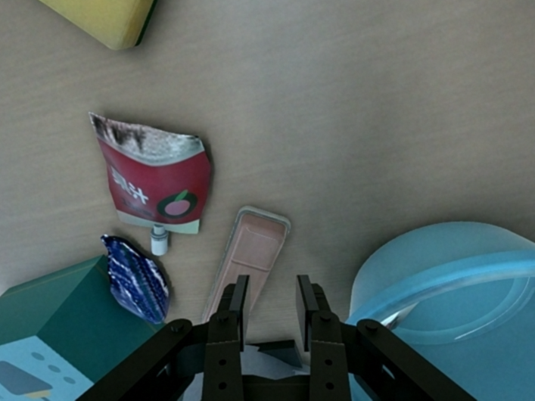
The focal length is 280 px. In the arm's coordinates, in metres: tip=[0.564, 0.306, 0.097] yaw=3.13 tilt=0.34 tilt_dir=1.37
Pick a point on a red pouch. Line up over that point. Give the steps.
Red pouch: pixel (165, 184)
Spot straight below the gripper: (279, 201)
Offset right in the picture ≈ -0.089 m
Offset up in the picture ≈ 0.029 m
Picture right, in the arm's axes = (cos(yaw), sin(yaw)) = (cos(3.13), sin(3.13)) = (-1.000, 0.012)
Picture up, in the arm's axes = (-sin(yaw), cos(yaw)) = (-0.012, -1.000)
Move = offset right × picture right + offset up × picture up = -0.089 × (-1.000, 0.012) + 0.029 × (-0.012, -1.000) = (0.089, -0.030) m
Goal = tip + move = (0.564, 0.306) + (0.089, -0.030) = (0.653, 0.276) m
Distance to move = √(0.089² + (-0.030)²) = 0.094 m
Lined up to begin with (within 0.02 m)? 0.094 ≥ 0.02, so no
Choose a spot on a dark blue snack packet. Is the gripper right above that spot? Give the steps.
Dark blue snack packet: pixel (141, 278)
Spot straight below the gripper: (279, 201)
Offset right in the picture ≈ -0.137 m
Offset up in the picture ≈ -0.081 m
Picture right, in the arm's axes = (cos(yaw), sin(yaw)) = (cos(3.13), sin(3.13)) = (-1.000, 0.012)
Picture up, in the arm's axes = (-sin(yaw), cos(yaw)) = (-0.012, -1.000)
Move = offset right × picture right + offset up × picture up = -0.137 × (-1.000, 0.012) + (-0.081) × (-0.012, -1.000) = (0.138, 0.079) m
Goal = tip + move = (0.564, 0.306) + (0.138, 0.079) = (0.702, 0.385) m
Distance to move = √(0.138² + 0.079²) = 0.159 m
Lined up (within 0.02 m)? 0.159 ≥ 0.02, so no
